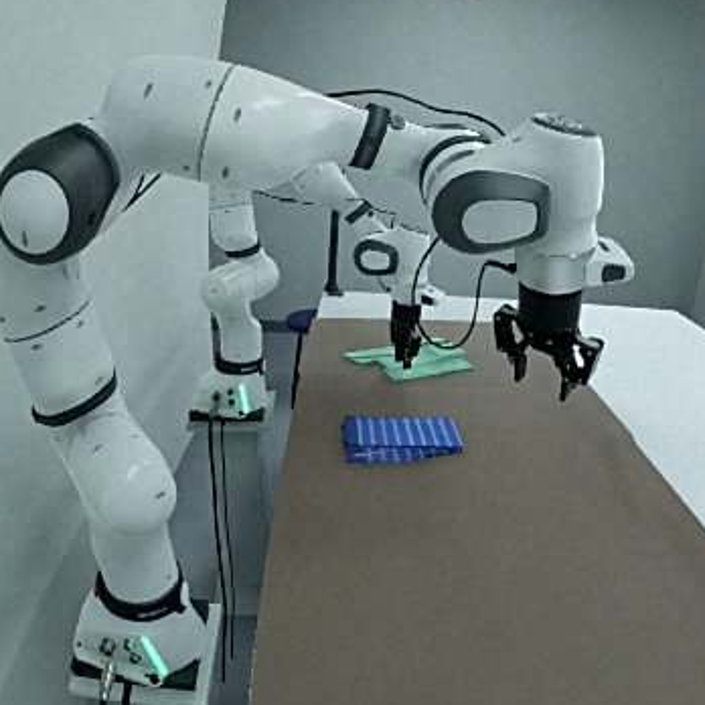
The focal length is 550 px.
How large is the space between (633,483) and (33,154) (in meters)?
1.090

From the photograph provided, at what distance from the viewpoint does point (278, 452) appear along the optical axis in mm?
2465

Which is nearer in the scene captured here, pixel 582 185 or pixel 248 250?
pixel 582 185

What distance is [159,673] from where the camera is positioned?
2.258ft

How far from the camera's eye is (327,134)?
0.510 metres

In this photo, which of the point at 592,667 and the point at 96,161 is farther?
the point at 592,667

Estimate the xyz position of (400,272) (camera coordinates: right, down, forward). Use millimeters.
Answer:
(109, -186, 1277)

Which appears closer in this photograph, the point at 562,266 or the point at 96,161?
the point at 96,161

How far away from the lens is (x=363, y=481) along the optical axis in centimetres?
100.5

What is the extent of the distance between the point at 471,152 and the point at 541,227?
0.100 meters

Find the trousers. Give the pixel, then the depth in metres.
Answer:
(363,440), 1.106 metres

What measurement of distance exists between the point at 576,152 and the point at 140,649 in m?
0.823

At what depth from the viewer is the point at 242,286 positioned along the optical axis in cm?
132.0

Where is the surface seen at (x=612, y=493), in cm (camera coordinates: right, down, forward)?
(48.9, 27.5, 94.5)

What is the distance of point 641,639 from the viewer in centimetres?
61.5

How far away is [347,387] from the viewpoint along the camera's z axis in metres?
1.371

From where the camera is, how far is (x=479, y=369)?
1.495 metres

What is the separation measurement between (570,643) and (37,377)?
2.360ft
